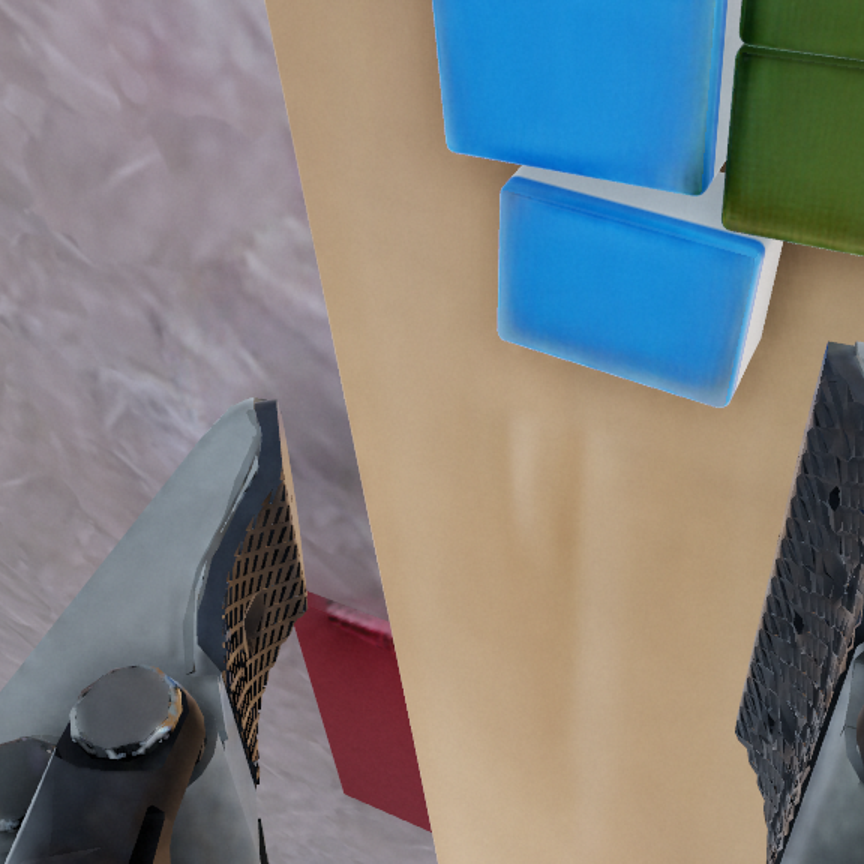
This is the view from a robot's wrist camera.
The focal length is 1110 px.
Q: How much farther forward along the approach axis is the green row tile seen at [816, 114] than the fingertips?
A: approx. 4.4 centimeters
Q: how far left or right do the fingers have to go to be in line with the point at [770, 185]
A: 3.1 centimeters right
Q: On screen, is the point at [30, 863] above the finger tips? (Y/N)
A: N
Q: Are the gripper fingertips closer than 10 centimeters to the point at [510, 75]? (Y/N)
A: Y
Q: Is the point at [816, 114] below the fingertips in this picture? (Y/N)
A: N
